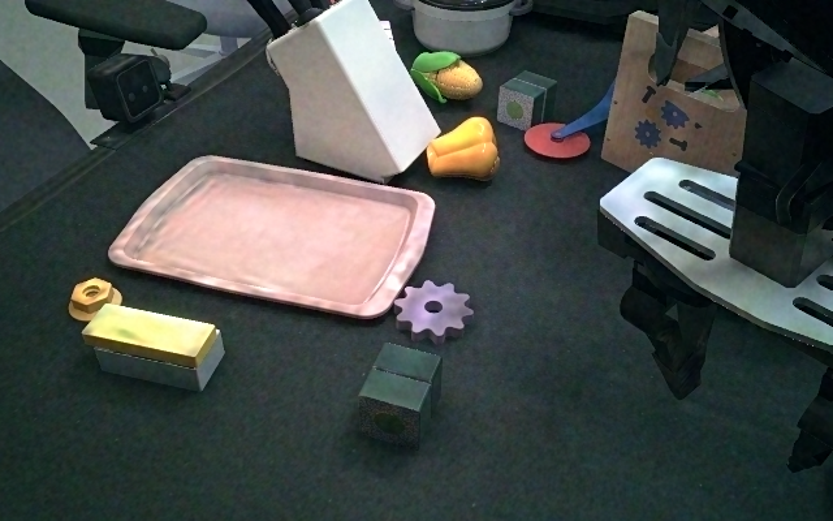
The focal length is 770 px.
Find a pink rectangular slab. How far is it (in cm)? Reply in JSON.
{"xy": [311, 218], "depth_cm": 61.7}
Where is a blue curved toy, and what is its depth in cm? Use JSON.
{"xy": [587, 124], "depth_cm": 71.3}
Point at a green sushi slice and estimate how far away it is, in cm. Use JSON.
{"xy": [393, 400], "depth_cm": 43.2}
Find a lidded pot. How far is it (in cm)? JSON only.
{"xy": [482, 25], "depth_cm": 81.1}
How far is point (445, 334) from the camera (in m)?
0.52
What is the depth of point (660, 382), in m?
0.49
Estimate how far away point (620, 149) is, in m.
0.67
